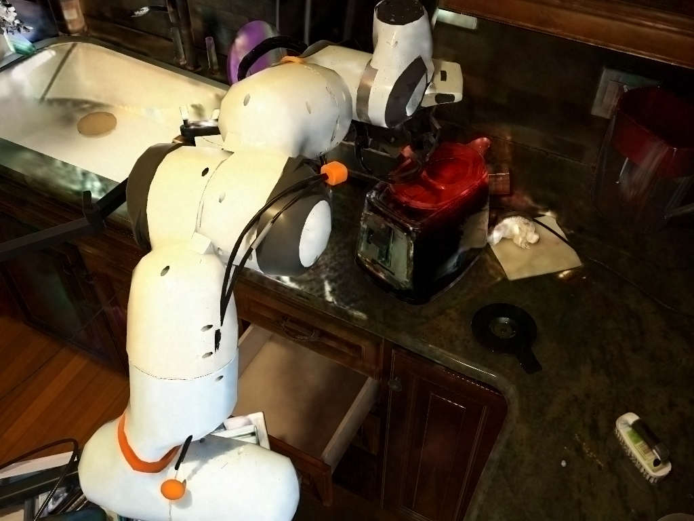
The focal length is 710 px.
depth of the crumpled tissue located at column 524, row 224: 1.445 metres.
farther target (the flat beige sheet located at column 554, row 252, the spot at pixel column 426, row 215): The flat beige sheet located at column 554, row 252.
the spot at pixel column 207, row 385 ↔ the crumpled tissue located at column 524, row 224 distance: 0.920 metres.
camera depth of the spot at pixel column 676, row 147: 1.268 metres.
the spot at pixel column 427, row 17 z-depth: 1.006 metres.
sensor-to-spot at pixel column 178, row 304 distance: 0.648 metres.
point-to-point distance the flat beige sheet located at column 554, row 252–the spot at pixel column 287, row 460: 0.821 metres.
